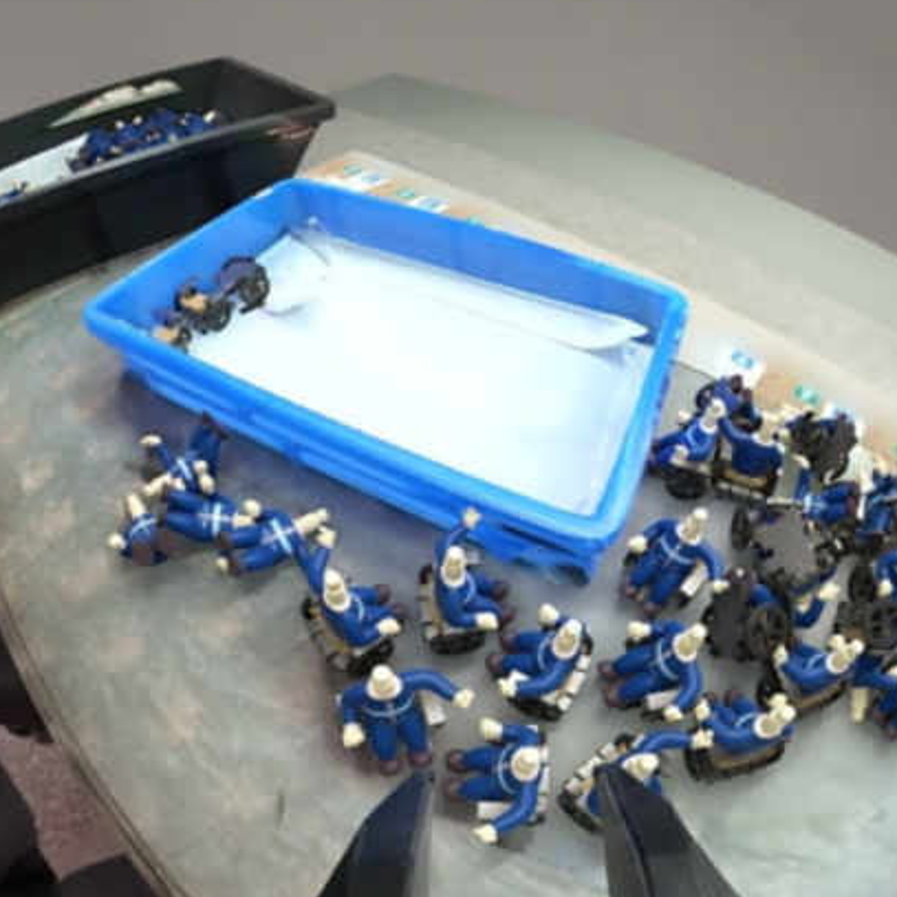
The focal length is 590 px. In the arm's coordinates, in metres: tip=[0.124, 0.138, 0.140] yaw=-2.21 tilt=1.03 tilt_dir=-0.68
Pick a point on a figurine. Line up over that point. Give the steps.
Figurine: pixel (666, 578)
Going straight down, the gripper lands at: (468, 834)
Error right in the image: about 0.093 m
Error up in the image: about 0.115 m
Image right, in the arm's axes = (cos(yaw), sin(yaw)) = (cos(-2.21), sin(-2.21)) = (-0.597, -0.803)
Image up, in the arm's axes = (-sin(yaw), cos(yaw)) = (0.803, -0.597)
Move = error right * image right + error up * image up = 0.093 * (-0.597, -0.803) + 0.115 * (0.803, -0.597) = (0.037, -0.143) m
Goal = tip + move = (0.124, 0.138) + (0.037, -0.143) = (0.161, -0.005) m
Length of the move = sqrt(0.037^2 + (-0.143)^2) = 0.148 m
Lined up already (within 0.02 m)? 0.148 >= 0.02, so no
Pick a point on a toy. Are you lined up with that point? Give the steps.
Toy: pixel (873, 629)
Going straight down, the gripper lands at: (468, 834)
Error right in the image: about 0.196 m
Error up in the image: about 0.071 m
Image right, in the arm's axes = (cos(yaw), sin(yaw)) = (cos(-2.21), sin(-2.21)) = (-0.597, -0.803)
Image up, in the arm's axes = (-sin(yaw), cos(yaw)) = (0.803, -0.597)
Move = error right * image right + error up * image up = 0.196 * (-0.597, -0.803) + 0.071 * (0.803, -0.597) = (-0.060, -0.200) m
Goal = tip + move = (0.124, 0.138) + (-0.060, -0.200) = (0.064, -0.062) m
Length of the move = sqrt((-0.060)^2 + (-0.200)^2) = 0.209 m
Lined up (within 0.02 m)? 0.209 >= 0.02, so no
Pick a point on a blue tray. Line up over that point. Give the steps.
Blue tray: pixel (303, 430)
Going straight down, the gripper lands at: (468, 834)
Error right in the image: about -0.087 m
Error up in the image: about 0.173 m
Image right, in the arm's axes = (cos(yaw), sin(yaw)) = (cos(-2.21), sin(-2.21)) = (-0.597, -0.803)
Image up, in the arm's axes = (-sin(yaw), cos(yaw)) = (0.803, -0.597)
Move = error right * image right + error up * image up = -0.087 * (-0.597, -0.803) + 0.173 * (0.803, -0.597) = (0.191, -0.033) m
Goal = tip + move = (0.124, 0.138) + (0.191, -0.033) = (0.315, 0.105) m
Length of the move = sqrt(0.191^2 + (-0.033)^2) = 0.194 m
Lined up already (within 0.02 m)? 0.194 >= 0.02, so no
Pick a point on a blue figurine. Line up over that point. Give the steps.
Blue figurine: pixel (192, 519)
Going straight down, the gripper lands at: (468, 834)
Error right in the image: about -0.146 m
Error up in the image: about 0.137 m
Image right, in the arm's axes = (cos(yaw), sin(yaw)) = (cos(-2.21), sin(-2.21)) = (-0.597, -0.803)
Image up, in the arm's axes = (-sin(yaw), cos(yaw)) = (0.803, -0.597)
Move = error right * image right + error up * image up = -0.146 * (-0.597, -0.803) + 0.137 * (0.803, -0.597) = (0.197, 0.035) m
Goal = tip + move = (0.124, 0.138) + (0.197, 0.035) = (0.321, 0.173) m
Length of the move = sqrt(0.197^2 + 0.035^2) = 0.200 m
Lined up already (within 0.02 m)? 0.200 >= 0.02, so no
